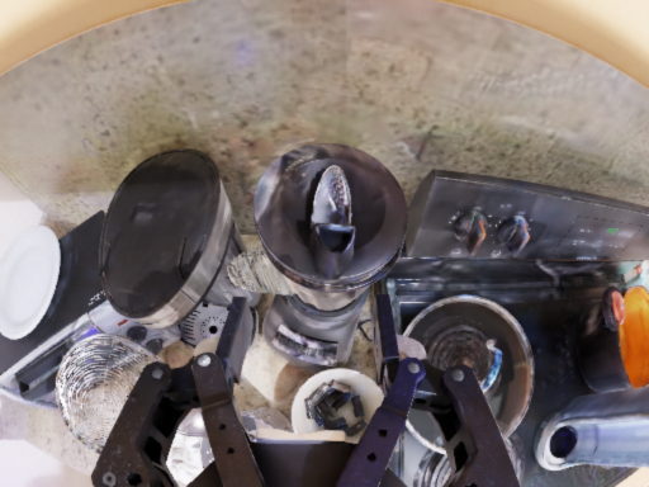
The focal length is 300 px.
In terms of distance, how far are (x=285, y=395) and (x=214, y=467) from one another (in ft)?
1.60

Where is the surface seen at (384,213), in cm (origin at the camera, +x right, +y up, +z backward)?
(5.7, 2.8, -28.3)

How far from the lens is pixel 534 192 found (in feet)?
1.06

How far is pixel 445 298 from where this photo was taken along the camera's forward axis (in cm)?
53.7

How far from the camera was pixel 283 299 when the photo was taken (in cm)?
49.4

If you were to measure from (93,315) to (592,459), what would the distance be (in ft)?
2.98

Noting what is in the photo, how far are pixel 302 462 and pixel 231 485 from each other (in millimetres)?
24

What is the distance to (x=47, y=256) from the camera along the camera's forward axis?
0.39 meters

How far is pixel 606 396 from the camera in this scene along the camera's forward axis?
13.79 inches

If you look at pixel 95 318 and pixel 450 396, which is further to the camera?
pixel 95 318

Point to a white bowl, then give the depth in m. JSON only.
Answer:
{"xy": [347, 377], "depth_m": 0.492}

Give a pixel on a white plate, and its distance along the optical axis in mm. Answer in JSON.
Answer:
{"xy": [24, 270], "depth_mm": 374}

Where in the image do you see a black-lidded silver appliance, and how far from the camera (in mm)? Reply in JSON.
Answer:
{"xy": [155, 213], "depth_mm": 308}

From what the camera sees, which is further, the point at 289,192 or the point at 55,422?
the point at 55,422

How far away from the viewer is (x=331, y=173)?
0.29m

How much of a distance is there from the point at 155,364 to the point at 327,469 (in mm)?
77

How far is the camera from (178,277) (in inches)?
11.26

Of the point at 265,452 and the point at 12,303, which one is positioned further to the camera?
the point at 12,303

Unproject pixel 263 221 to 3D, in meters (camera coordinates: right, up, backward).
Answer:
(-0.056, 0.020, -0.272)

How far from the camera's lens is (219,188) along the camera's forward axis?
1.075 feet
